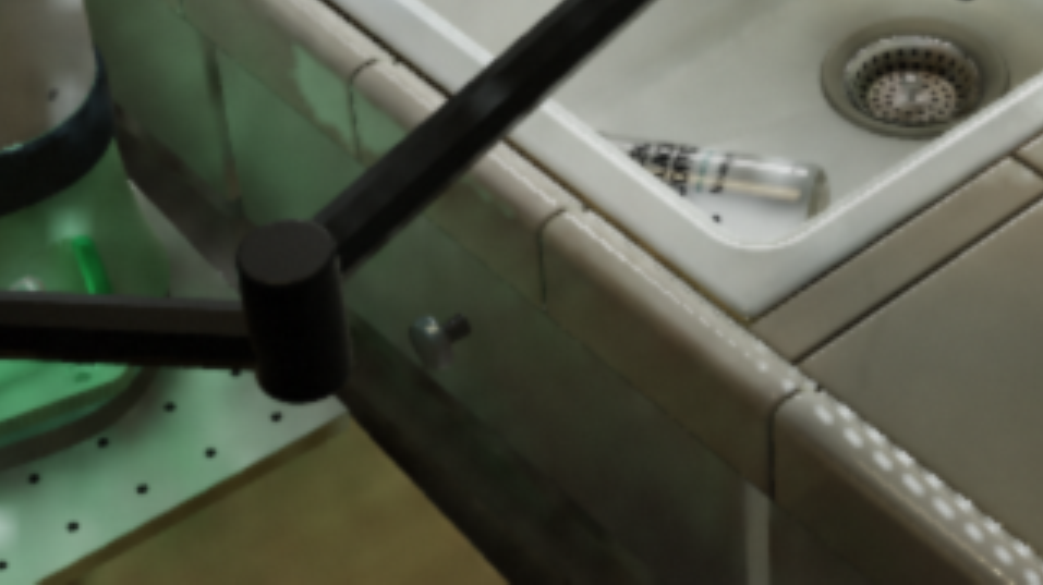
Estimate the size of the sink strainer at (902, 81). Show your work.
Actual size ≈ 8.1 cm
Edges: (843, 81), (980, 81)
Size in the image = 980 - 843 = 137 px
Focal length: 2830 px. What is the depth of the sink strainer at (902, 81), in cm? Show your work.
Depth = focal length · actual size / size in the image = 2830 · 8.1 / 137 = 167.3 cm
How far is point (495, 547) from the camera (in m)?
1.50
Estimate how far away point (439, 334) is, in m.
1.39
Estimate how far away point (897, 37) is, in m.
1.71
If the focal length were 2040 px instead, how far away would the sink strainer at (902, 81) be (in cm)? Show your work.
Depth = focal length · actual size / size in the image = 2040 · 8.1 / 137 = 120.6 cm
